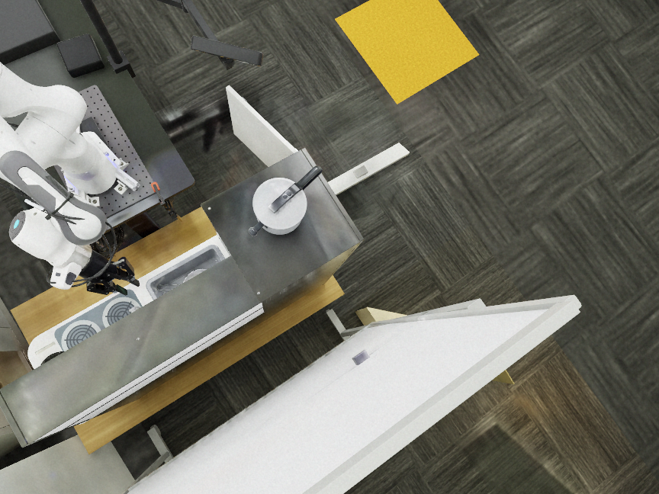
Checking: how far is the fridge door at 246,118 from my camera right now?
Around 1.31 metres.

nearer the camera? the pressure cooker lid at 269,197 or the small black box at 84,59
The pressure cooker lid.

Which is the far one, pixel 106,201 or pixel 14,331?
Pixel 14,331.

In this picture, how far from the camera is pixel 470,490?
Around 2.22 metres.

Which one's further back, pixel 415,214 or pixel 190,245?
Pixel 415,214.

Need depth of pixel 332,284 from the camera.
Around 2.08 metres.

